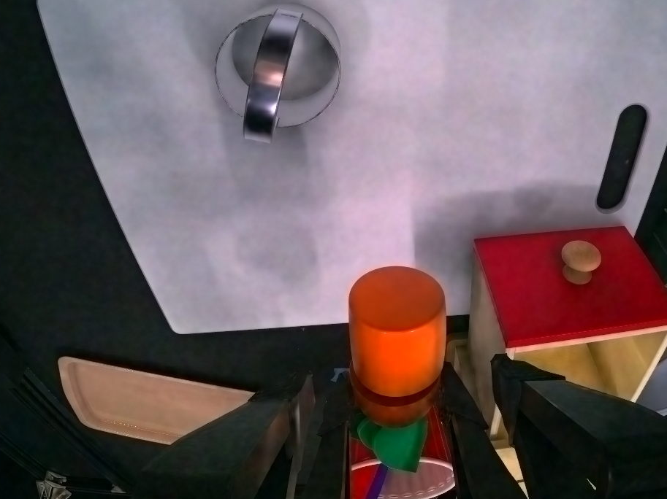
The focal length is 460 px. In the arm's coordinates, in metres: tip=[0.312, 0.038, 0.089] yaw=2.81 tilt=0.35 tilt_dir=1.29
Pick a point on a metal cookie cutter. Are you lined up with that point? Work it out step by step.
Metal cookie cutter: pixel (259, 118)
Spot straight below the gripper: (397, 342)
Gap right in the image ~ -0.044 m
Gap up in the image ~ 0.058 m
Image right, in the arm's axes = (cos(yaw), sin(yaw)) = (cos(2.81), sin(2.81)) = (-0.946, 0.326)
Image up, in the arm's axes = (-sin(yaw), cos(yaw)) = (-0.326, -0.946)
Move = gap right * image right + gap up * image up = -0.044 * (-0.946, 0.326) + 0.058 * (-0.326, -0.946) = (0.023, -0.069) m
New position = tip + move = (0.312, 0.038) + (0.023, -0.069) = (0.335, -0.031) m
Length of the move = sqrt(0.023**2 + (-0.069)**2) = 0.073 m
Lined up (within 0.02 m)? 0.073 >= 0.02, so no
